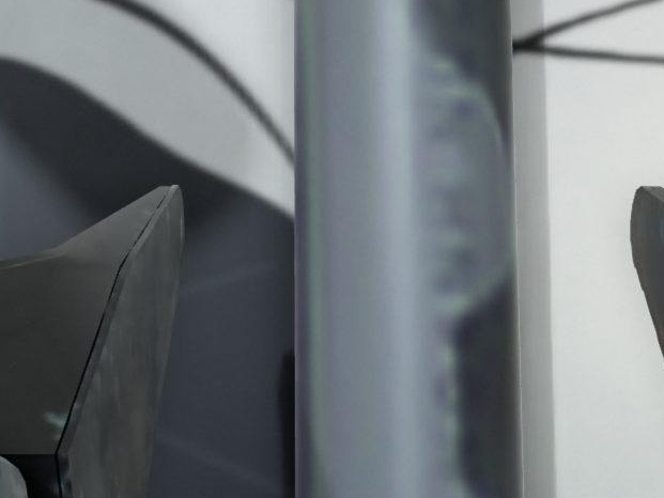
[request] is it lined up with the spot at (x=645, y=2) within 2.3cm or not
(Y/N)
[reply] N
[request] Distance and direction, both horizontal and vertical, from the gripper's aim to the spot at (x=142, y=67), in cm?
[reply] 3.2cm to the left and 0.4cm up
[request] find the forward offset of the spot at (x=142, y=67) from the fingertips along the tool axis
Answer in cm.
[reply] 3.7cm
[request] What's the depth to the spot at (x=645, y=2), in cm?
[reply] 16.4cm
